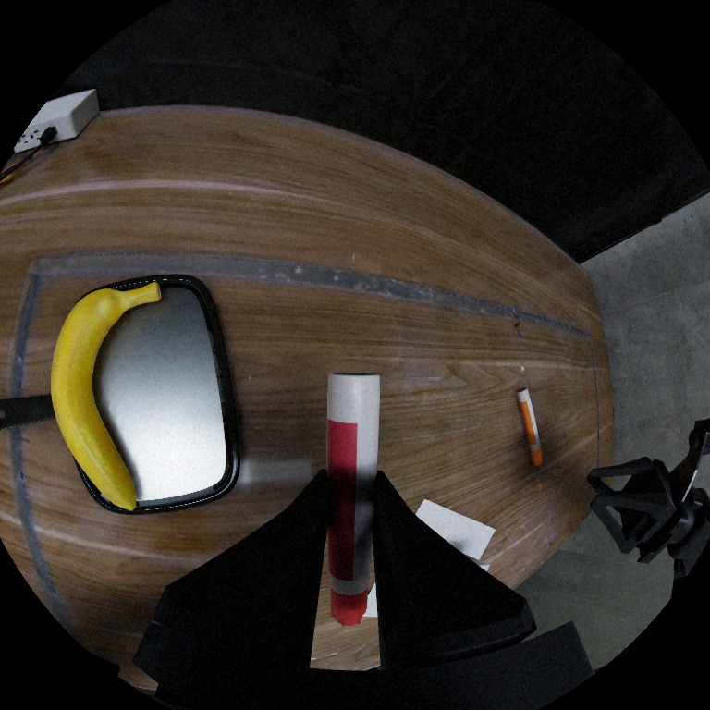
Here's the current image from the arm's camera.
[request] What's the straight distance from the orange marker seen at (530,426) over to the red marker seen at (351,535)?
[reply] around 35.2 cm
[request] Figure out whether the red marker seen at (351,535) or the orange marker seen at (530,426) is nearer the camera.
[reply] the red marker
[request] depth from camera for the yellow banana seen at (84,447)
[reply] around 10.9 cm
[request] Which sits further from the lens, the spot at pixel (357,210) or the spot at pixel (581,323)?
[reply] the spot at pixel (581,323)
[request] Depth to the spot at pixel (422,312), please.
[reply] around 29.5 cm
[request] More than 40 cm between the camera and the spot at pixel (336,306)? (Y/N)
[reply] N
